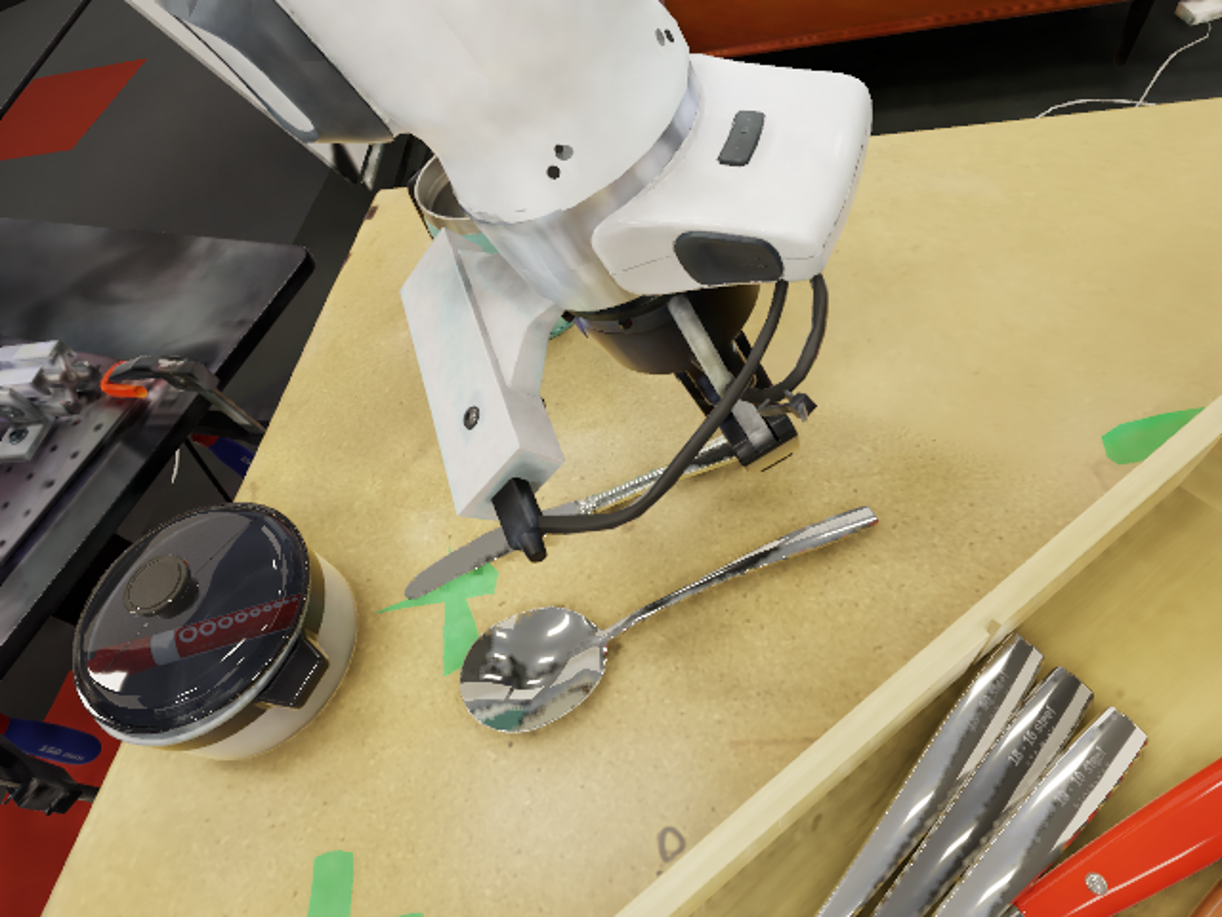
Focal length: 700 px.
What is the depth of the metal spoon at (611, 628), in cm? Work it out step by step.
Actual span ≈ 22.4 cm
Opposite edges: (464, 702), (849, 510)
Apparent span = √((849 - 464)² + (702 - 510)²) = 430 px
Distance = focal length · actual span / apparent span = 700 · 22.4 / 430 = 36.5 cm
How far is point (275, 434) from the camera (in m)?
0.508
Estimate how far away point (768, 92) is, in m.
0.214
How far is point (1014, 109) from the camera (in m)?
1.592
